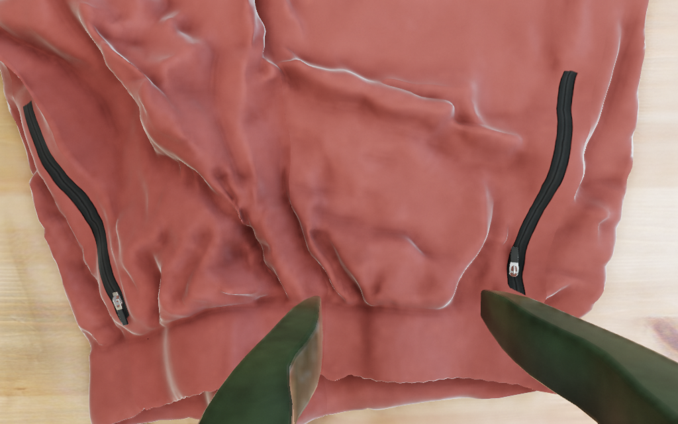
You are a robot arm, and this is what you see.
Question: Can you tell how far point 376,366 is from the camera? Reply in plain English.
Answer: Approximately 0.225m.

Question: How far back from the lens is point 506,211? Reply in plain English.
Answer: Looks like 0.244m.

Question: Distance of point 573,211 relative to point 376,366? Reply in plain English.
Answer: That's roughly 0.163m.

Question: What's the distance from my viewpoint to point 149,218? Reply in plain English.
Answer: I'd say 0.211m.

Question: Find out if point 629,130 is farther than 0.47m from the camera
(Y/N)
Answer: N

